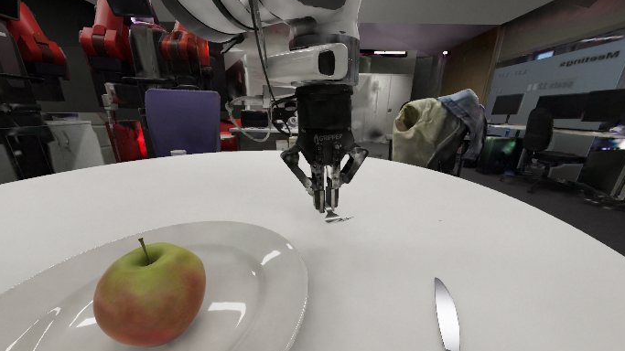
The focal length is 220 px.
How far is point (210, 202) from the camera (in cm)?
45.2
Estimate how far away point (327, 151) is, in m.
0.313
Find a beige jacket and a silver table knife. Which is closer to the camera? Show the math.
Beige jacket: at (425, 137), depth ≈ 140.2 cm
Silver table knife: at (446, 310), depth ≈ 21.2 cm
Comparison: 21.2 < 140.2
Closer to the camera: silver table knife
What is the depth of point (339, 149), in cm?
31.1
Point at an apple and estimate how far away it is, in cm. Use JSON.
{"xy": [142, 289], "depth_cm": 14.2}
